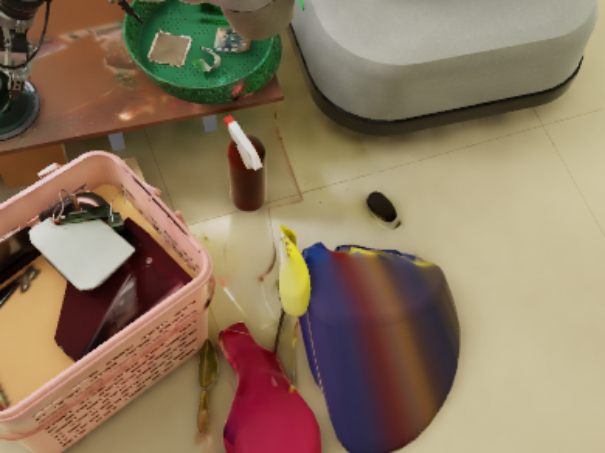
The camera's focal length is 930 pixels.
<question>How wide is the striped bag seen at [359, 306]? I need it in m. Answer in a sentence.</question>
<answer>In reality, the striped bag seen at [359, 306] is 0.30 m wide.</answer>
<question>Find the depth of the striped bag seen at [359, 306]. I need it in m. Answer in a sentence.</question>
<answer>Measured from the camera, the striped bag seen at [359, 306] is 1.61 m away.</answer>
